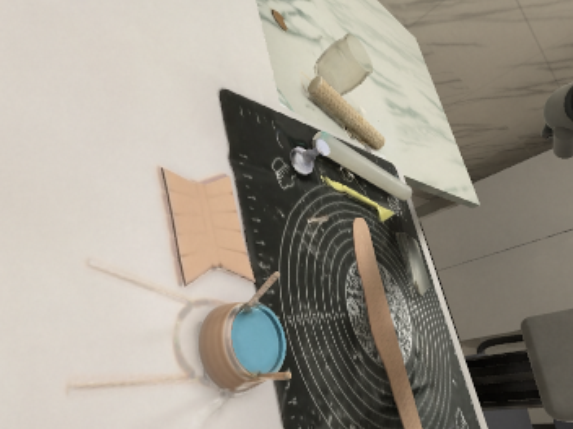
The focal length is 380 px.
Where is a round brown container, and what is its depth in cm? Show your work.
Pixel: (243, 350)
Edge pixels: (198, 339), (283, 329)
Apparent span = sqrt((283 - 198)**2 + (339 - 329)**2) = 86 px
Real span ~ 6.9 cm
Distance = focal length * real span / apparent span = 380 * 6.9 / 86 = 30.5 cm
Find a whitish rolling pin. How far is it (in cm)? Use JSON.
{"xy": [345, 158], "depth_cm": 52.4}
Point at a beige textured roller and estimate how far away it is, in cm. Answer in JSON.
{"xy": [362, 127], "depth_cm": 62.7}
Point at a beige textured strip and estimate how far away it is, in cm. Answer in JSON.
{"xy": [381, 312], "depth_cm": 48.5}
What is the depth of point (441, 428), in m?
0.497
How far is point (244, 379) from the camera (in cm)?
27.9
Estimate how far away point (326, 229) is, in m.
0.469
